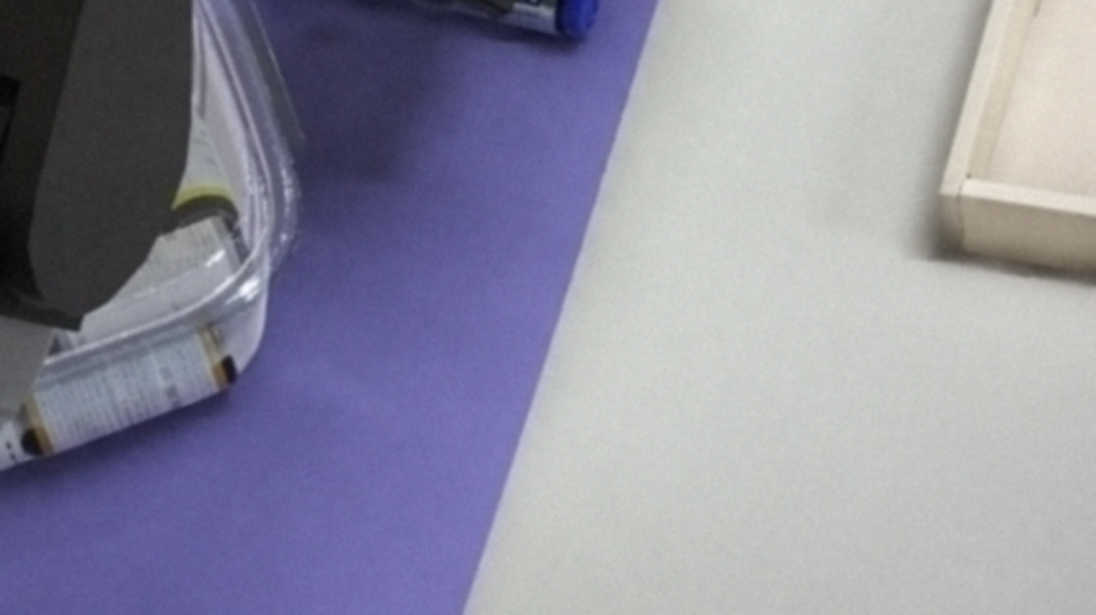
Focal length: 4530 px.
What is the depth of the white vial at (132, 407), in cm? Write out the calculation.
Actual size ≈ 6.5 cm
Edge pixels: (22, 448), (236, 369)
Size in pixels = √((236 − 22)² + (448 − 369)²) = 228 px
Depth = focal length × actual size ÷ size in pixels = 4530 × 6.5 ÷ 228 = 129.1 cm
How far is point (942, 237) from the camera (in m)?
1.312
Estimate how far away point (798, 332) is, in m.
1.298
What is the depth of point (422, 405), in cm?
129.8
